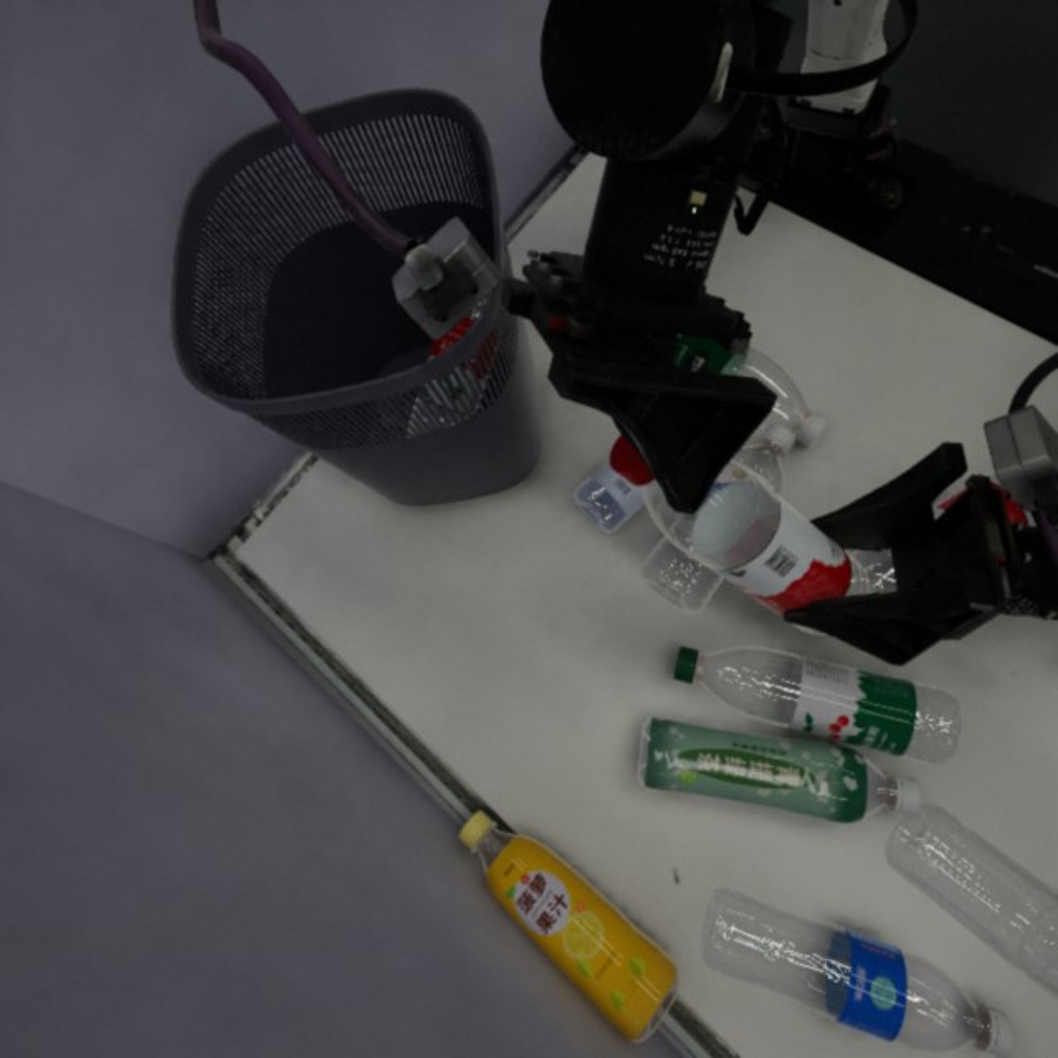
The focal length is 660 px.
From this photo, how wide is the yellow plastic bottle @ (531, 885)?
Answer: 6.4 centimeters
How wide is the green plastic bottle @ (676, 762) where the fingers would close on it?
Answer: 5.6 centimeters
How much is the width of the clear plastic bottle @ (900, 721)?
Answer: 6.2 centimeters
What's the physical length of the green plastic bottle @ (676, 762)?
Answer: 21.1 centimeters
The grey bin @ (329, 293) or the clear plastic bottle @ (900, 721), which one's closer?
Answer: the clear plastic bottle
